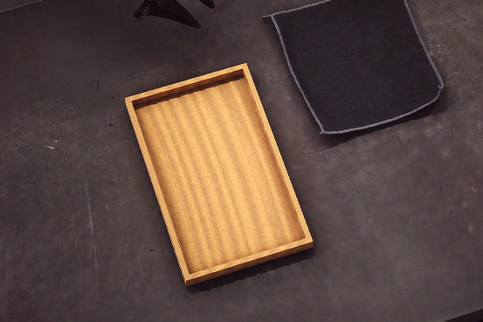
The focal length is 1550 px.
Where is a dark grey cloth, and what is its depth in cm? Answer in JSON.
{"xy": [355, 77], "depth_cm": 247.4}
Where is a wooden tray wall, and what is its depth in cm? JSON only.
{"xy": [307, 233], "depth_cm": 233.5}
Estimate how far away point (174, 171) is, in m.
2.393
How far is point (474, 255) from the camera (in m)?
2.351
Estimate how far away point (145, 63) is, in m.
2.482
